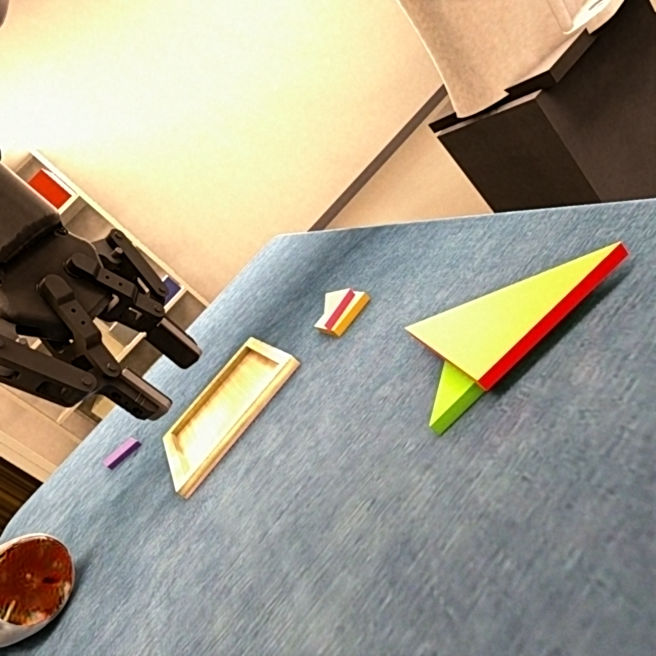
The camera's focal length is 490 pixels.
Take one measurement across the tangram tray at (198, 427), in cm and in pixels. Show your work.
Physical size ≈ 11.5 cm
Edges: (171, 472), (275, 348)
Apparent size = √((275 − 171)² + (472 − 348)²) = 162 px
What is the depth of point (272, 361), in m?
0.369
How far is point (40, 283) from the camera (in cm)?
28.3
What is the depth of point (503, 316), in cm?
18.9
